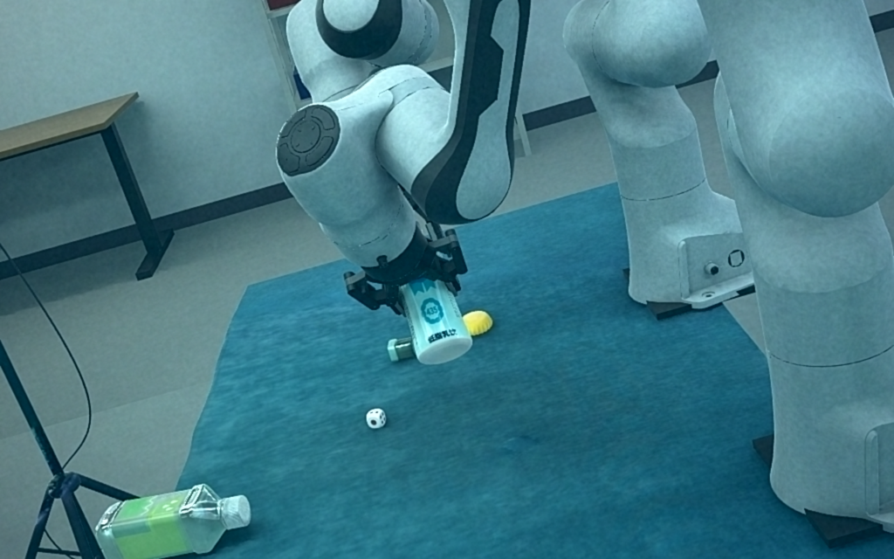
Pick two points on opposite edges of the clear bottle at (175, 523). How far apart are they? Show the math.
Actual span ≈ 13.9 cm
Endpoints: (97, 540), (223, 514)
Span in pixels = √((223 − 97)² + (540 − 514)²) = 129 px
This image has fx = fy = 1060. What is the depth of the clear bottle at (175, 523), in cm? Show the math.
Distance = focal length × actual span / span in pixels = 1060 × 13.9 / 129 = 114.2 cm
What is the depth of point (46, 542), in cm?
279.9
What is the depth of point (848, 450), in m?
0.86
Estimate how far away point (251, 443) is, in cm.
132.4
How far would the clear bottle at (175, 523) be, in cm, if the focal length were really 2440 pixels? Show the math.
Distance = focal length × actual span / span in pixels = 2440 × 13.9 / 129 = 262.9 cm
